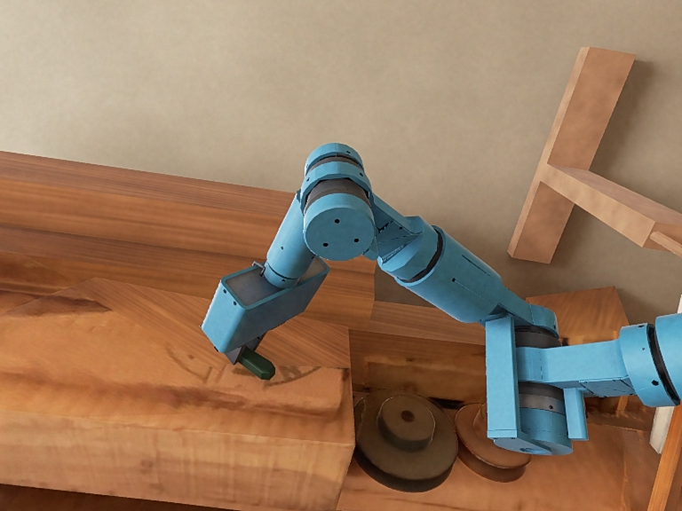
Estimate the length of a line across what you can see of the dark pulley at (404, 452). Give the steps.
Real span: about 16.6 cm
Edges: (404, 492), (406, 391)
Span in the image = sqrt((406 - 404)^2 + (492 - 391)^2) = 101 px
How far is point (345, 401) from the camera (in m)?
0.521
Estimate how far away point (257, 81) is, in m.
1.163
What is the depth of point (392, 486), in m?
0.568
